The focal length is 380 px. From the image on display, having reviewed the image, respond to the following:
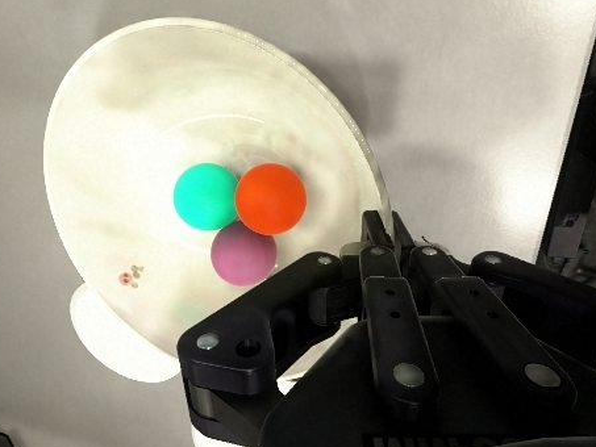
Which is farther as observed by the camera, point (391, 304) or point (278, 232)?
point (278, 232)

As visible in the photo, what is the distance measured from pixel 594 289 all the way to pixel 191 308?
20.3cm

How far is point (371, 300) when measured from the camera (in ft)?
0.314

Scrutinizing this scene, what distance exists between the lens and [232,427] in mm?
85

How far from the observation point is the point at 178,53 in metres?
0.170

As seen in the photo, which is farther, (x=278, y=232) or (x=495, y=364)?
(x=278, y=232)

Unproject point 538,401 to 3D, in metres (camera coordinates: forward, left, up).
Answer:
(0.069, -0.044, -0.032)

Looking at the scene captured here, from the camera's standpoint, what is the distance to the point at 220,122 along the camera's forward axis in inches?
8.50

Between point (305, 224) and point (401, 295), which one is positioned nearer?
point (401, 295)

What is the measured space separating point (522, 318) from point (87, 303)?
0.295 m

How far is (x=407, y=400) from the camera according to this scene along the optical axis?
0.226 ft

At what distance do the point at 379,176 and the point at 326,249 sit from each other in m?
0.090

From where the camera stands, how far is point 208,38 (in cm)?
15.1

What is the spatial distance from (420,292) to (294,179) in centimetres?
9.4

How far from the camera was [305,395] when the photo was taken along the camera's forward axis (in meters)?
0.077

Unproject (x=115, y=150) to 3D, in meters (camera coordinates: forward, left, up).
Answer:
(0.212, 0.104, 0.041)

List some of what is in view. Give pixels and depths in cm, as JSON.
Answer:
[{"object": "orange ball", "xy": [263, 211], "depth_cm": 19.0}, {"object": "green ball", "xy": [200, 182], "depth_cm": 20.2}, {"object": "purple ball", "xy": [237, 257], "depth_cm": 20.5}]

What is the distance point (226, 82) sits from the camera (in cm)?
19.3
